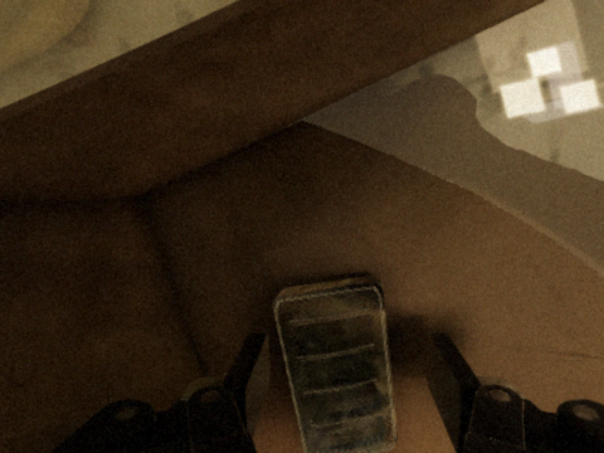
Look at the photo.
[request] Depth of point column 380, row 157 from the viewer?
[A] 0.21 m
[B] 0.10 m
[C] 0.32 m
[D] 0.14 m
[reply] [D]
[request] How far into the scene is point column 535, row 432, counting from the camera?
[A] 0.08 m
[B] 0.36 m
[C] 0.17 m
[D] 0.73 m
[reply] [A]
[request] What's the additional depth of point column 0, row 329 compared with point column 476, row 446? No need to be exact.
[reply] 0.04 m
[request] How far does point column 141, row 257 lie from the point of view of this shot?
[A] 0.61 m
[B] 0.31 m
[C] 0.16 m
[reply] [C]
